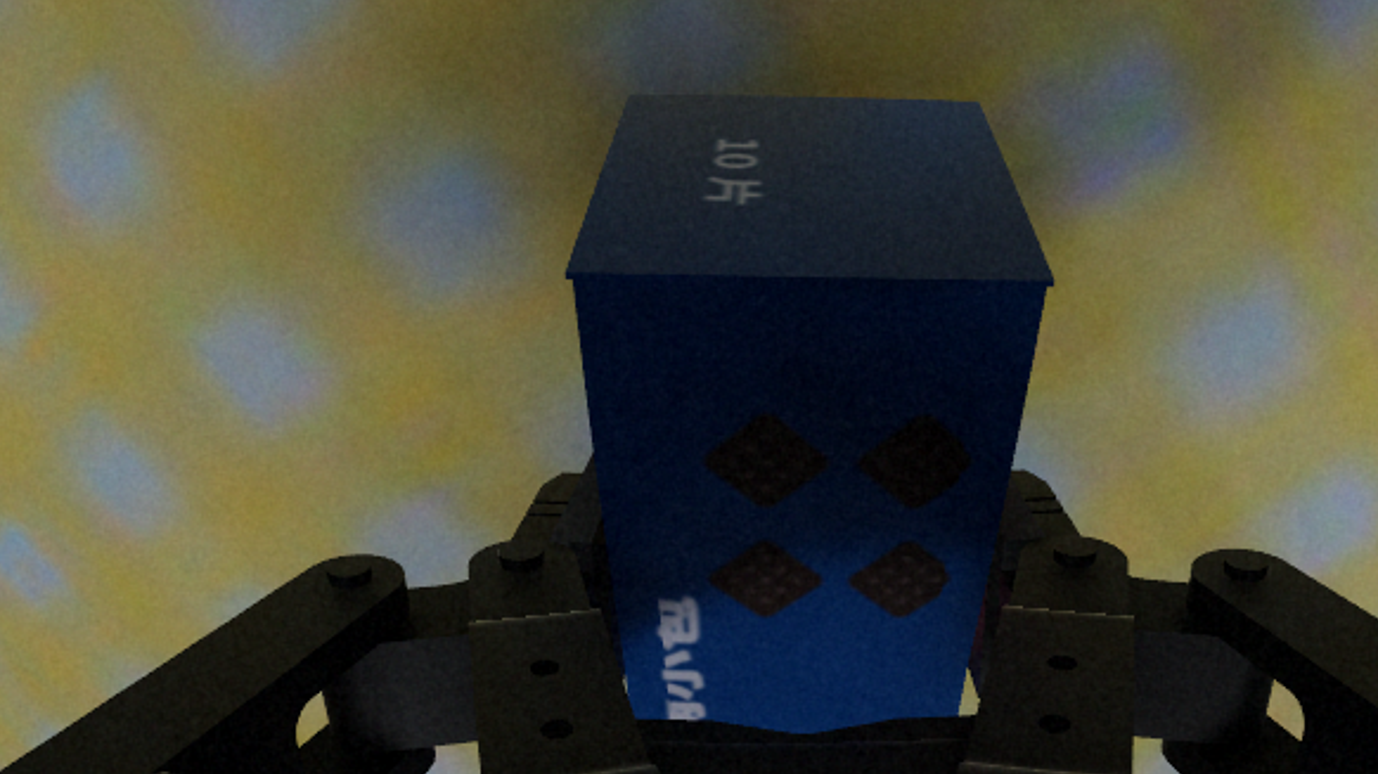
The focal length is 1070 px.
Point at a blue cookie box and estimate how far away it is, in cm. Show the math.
Location: (739, 271)
Opposite edges: (587, 409), (1020, 419)
Size in the image = √((1020 - 587)² + (419 - 409)²) = 433 px
Actual size ≈ 4.4 cm
Distance = focal length × actual size / size in the image = 1070 × 4.4 / 433 = 10.9 cm
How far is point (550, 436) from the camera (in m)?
0.210
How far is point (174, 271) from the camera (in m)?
0.197
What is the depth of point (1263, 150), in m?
0.191
